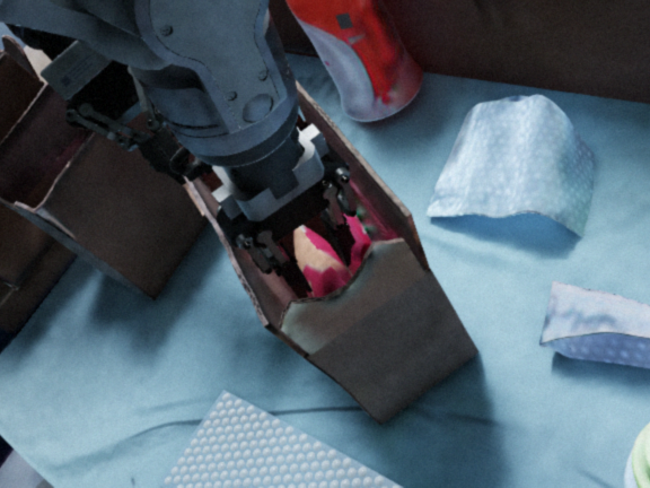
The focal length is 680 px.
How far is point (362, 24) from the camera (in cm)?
67.1
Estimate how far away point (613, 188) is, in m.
0.602
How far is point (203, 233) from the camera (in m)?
0.805
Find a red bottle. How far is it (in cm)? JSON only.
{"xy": [374, 72], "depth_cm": 71.6}
